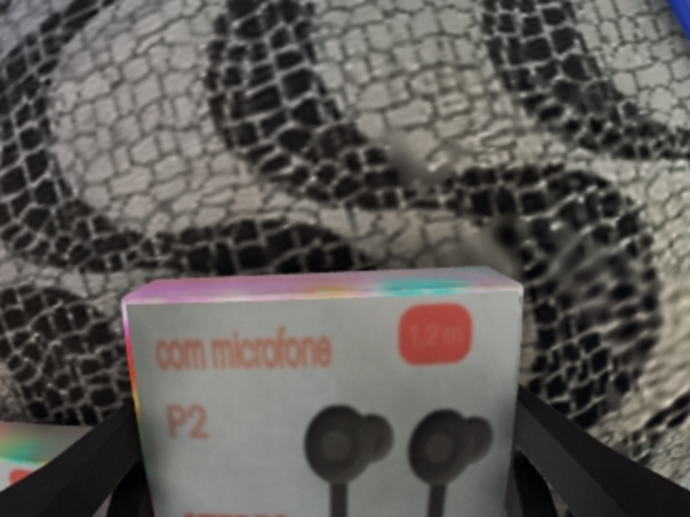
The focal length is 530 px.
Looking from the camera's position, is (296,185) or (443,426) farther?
(296,185)

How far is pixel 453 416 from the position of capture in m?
0.099

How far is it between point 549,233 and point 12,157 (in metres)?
0.146

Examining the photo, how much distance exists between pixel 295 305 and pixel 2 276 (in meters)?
0.094

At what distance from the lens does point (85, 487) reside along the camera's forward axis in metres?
0.072

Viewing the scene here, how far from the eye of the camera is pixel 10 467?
0.348 feet

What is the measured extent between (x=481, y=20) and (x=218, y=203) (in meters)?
0.083

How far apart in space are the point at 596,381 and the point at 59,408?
0.503 feet

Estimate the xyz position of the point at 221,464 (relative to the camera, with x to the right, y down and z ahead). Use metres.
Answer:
(-0.024, 0.041, 0.098)

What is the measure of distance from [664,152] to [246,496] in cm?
13.8

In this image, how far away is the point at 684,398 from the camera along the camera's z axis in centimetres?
13.6

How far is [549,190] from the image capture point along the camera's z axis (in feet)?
0.426

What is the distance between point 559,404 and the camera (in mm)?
135

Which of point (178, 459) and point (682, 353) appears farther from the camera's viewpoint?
point (682, 353)

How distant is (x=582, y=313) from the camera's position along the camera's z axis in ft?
0.434

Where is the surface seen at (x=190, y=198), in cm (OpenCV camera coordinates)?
(-3.9, -1.5, 12.9)

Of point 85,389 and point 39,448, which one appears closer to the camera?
point 39,448

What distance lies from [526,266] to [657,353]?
0.166ft

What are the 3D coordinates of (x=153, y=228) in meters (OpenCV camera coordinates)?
(-0.049, -0.008, 0.130)

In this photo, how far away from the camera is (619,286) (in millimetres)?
132

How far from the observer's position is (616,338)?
13.3 centimetres
